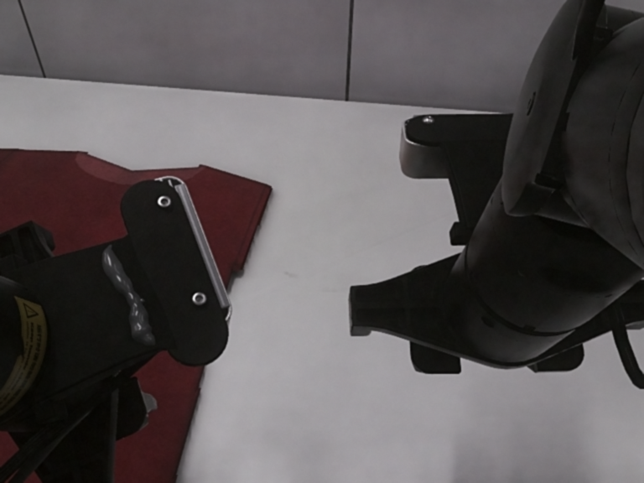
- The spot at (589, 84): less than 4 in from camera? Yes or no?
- no
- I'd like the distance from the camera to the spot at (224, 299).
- 9.8 in
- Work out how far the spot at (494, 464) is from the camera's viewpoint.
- 17.3 in
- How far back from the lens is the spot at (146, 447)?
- 17.4 in
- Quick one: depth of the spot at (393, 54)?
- 28.8 in
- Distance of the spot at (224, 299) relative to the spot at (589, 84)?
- 6.5 in
